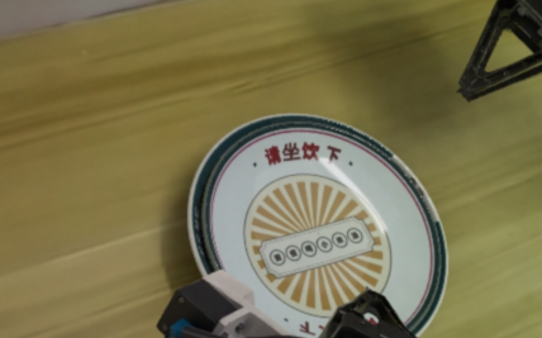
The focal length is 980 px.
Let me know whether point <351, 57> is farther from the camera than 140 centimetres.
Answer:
No
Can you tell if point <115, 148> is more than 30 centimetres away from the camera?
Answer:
Yes
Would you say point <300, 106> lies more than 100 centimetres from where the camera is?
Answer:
No
